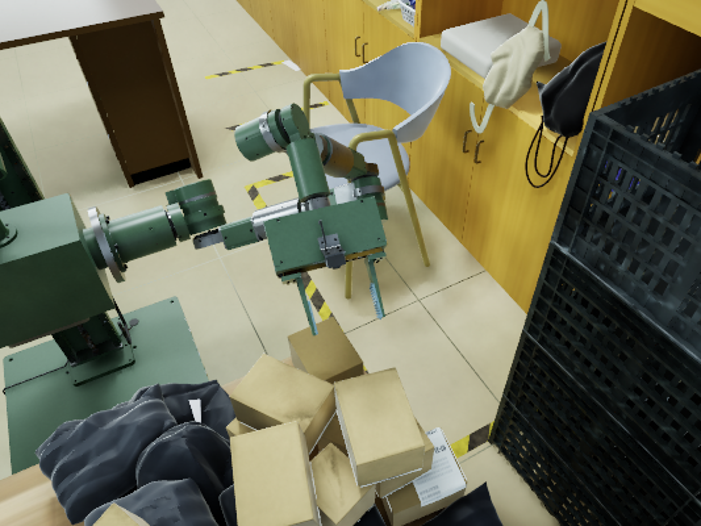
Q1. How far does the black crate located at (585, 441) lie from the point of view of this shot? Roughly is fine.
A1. approx. 1.2 metres

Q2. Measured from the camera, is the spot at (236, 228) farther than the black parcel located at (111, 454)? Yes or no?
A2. yes

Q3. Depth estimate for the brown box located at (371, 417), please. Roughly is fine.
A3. approx. 0.7 metres

